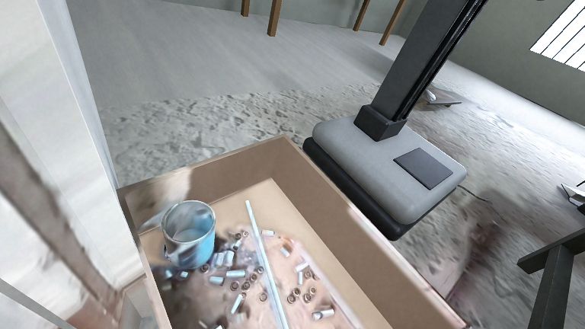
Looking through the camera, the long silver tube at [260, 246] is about 64 centimeters away.
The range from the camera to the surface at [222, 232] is 65 centimeters.
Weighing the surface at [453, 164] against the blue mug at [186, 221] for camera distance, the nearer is the blue mug at [186, 221].
